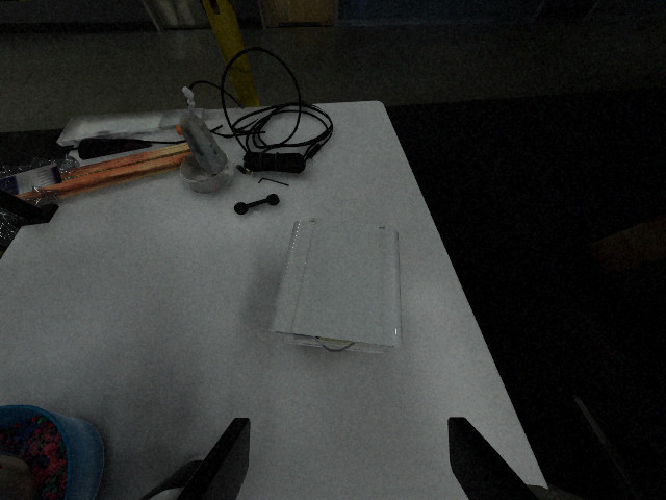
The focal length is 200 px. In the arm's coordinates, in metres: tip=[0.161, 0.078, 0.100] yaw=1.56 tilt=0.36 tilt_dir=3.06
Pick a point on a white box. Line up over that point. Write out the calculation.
White box: pixel (362, 295)
Spot straight below the gripper: (334, 375)
Offset right in the picture ≈ 0.021 m
Offset up in the picture ≈ 0.075 m
Picture right, in the arm's axes = (cos(yaw), sin(yaw)) = (cos(1.56), sin(1.56)) = (0.011, 1.000)
Picture up, in the arm's axes = (-sin(yaw), cos(yaw)) = (-1.000, 0.011)
Move = offset right × picture right + offset up × picture up = 0.021 × (0.011, 1.000) + 0.075 × (-1.000, 0.011) = (-0.075, 0.022) m
New position = tip + move = (0.161, 0.078) + (-0.075, 0.022) = (0.086, 0.100) m
Length of the move = √((-0.075)² + 0.022²) = 0.078 m
Lined up to begin with (within 0.02 m)? 0.078 ≥ 0.02, so no
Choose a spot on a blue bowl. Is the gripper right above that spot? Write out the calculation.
Blue bowl: pixel (78, 439)
Spot straight below the gripper: (334, 375)
Offset right in the picture ≈ -0.259 m
Offset up in the picture ≈ -0.049 m
Picture right, in the arm's axes = (cos(yaw), sin(yaw)) = (cos(1.56), sin(1.56)) = (0.011, 1.000)
Picture up, in the arm's axes = (-sin(yaw), cos(yaw)) = (-1.000, 0.011)
Move = offset right × picture right + offset up × picture up = -0.259 × (0.011, 1.000) + (-0.049) × (-1.000, 0.011) = (0.046, -0.260) m
New position = tip + move = (0.161, 0.078) + (0.046, -0.260) = (0.207, -0.182) m
Length of the move = √(0.046² + (-0.260)²) = 0.264 m
Lined up (within 0.02 m)? 0.264 ≥ 0.02, so no
